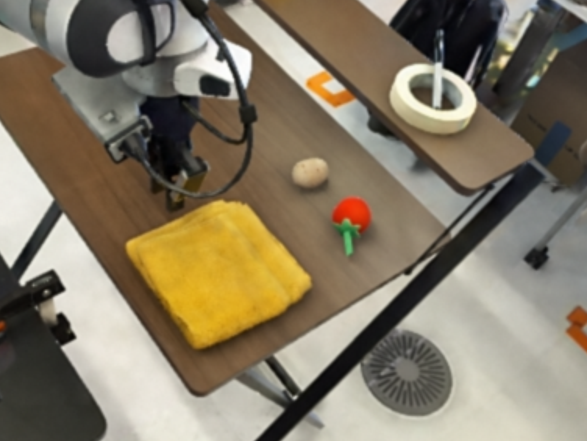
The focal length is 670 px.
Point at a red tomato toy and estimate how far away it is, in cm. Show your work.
Pixel: (355, 224)
Opposite edges: (337, 231), (371, 215)
Size in the image = sqrt((371 - 337)**2 + (231 - 215)**2) = 38 px
Real size ~ 5.0 cm
Distance = focal length * real size / size in the image = 670 * 5.0 / 38 = 88.2 cm
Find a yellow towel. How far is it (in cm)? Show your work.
Pixel: (224, 243)
Opposite edges: (162, 304), (271, 234)
Size in the image = sqrt((271 - 162)**2 + (304 - 234)**2) = 130 px
Real size ~ 17.2 cm
Distance = focal length * real size / size in the image = 670 * 17.2 / 130 = 88.6 cm
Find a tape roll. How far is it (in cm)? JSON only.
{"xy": [453, 122], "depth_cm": 87.9}
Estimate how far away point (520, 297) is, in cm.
182.7
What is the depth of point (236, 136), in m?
1.01
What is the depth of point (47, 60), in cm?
105.0
